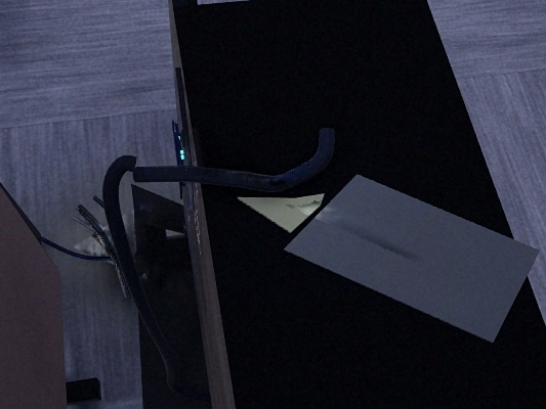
**Question:** What's the distance from my viewpoint to the point at <531, 20> (cm)? No need to be exact. Leave out the unit.
**Answer:** 133

**Question:** What's the distance from my viewpoint to the point at <500, 101> (cm)? No need to be exact. Leave out the unit.
**Answer:** 123

**Question:** What's the distance from my viewpoint to the point at <124, 38> (cm)? No need to be exact. Leave out the unit.
**Answer:** 121

